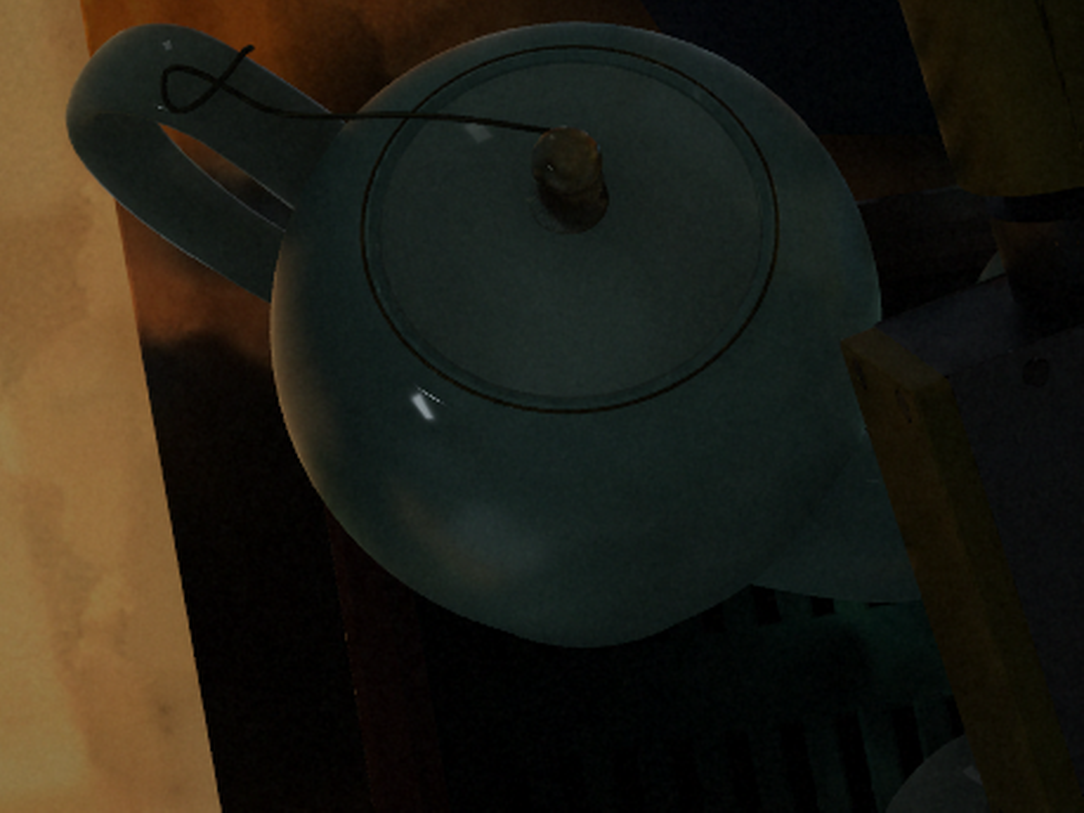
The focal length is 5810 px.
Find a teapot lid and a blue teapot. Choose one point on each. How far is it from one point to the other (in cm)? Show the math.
Teapot lid: at (475, 258), depth ≈ 99.2 cm
Blue teapot: at (485, 497), depth ≈ 99.2 cm
Offset in the image plane ≈ 4.1 cm
Depth offset = 99.2 - 99.2 = 0.0 cm
Distance = √(offset in the image plane² + depth offset²) = √(4.1² + 0.0²) = 4.1 cm
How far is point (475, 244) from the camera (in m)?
0.993
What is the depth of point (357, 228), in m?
1.007
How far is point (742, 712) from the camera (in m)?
1.068
